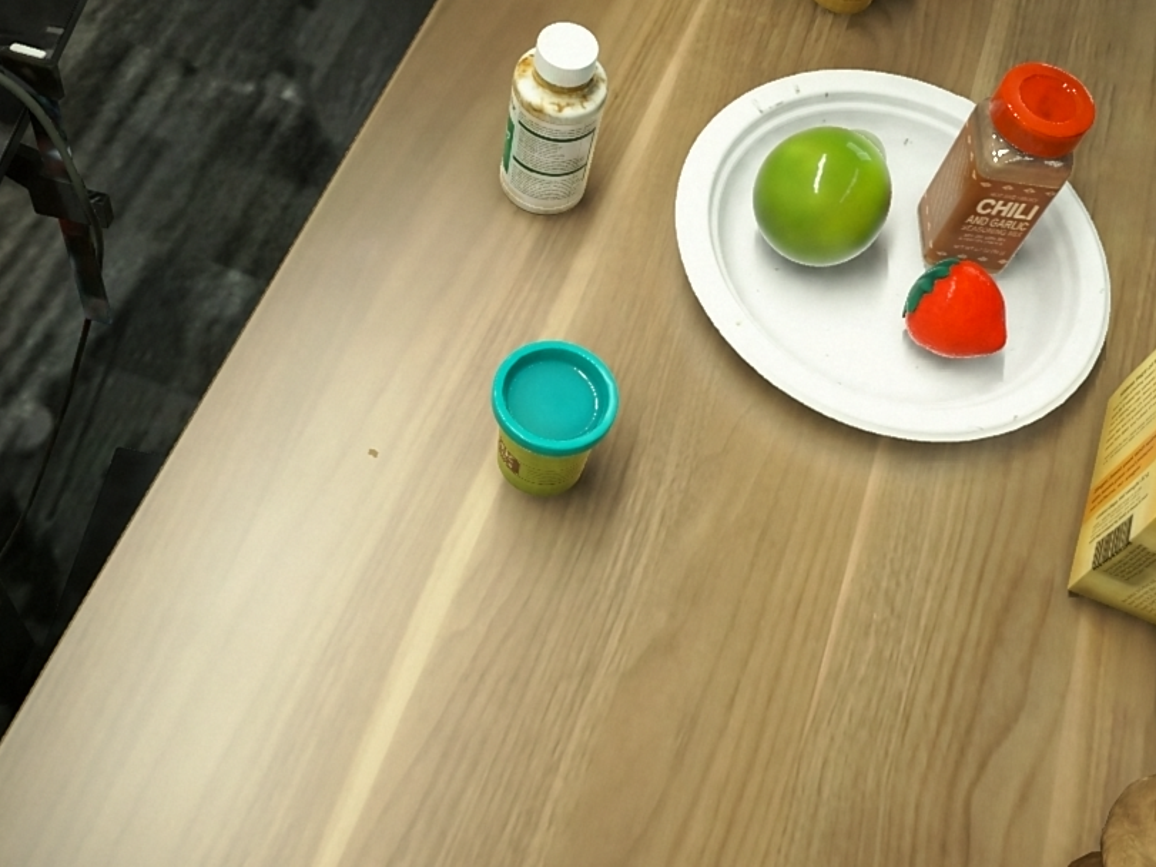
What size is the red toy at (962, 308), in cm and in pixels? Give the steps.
Actual size ~ 4.7 cm
Edge pixels: (904, 308), (1006, 308)
Apparent size = 1006 - 904 = 102 px
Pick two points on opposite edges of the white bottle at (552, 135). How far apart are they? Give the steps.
Actual size ~ 4.1 cm
Edge pixels: (507, 126), (595, 144)
Apparent size = sqrt((595 - 507)**2 + (144 - 126)**2) = 90 px
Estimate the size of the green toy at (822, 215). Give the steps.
Actual size ~ 6.5 cm
Edge pixels: (822, 125), (822, 266)
Apparent size = 266 - 125 = 141 px
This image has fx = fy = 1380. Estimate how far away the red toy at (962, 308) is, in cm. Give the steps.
Distance = focal length * actual size / apparent size = 1380 * 4.7 / 102 = 63.6 cm
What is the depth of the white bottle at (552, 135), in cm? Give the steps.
Distance = focal length * actual size / apparent size = 1380 * 4.1 / 90 = 62.9 cm
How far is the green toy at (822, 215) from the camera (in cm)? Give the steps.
Distance = focal length * actual size / apparent size = 1380 * 6.5 / 141 = 63.6 cm
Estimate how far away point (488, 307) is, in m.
0.631
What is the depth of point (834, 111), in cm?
71.2
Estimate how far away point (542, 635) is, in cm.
55.8
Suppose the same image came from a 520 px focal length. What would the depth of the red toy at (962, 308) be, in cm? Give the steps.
Distance = focal length * actual size / apparent size = 520 * 4.7 / 102 = 24.0 cm
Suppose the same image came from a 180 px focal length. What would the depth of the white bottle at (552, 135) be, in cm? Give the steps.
Distance = focal length * actual size / apparent size = 180 * 4.1 / 90 = 8.2 cm
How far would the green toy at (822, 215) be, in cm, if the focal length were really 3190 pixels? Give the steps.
Distance = focal length * actual size / apparent size = 3190 * 6.5 / 141 = 147.1 cm
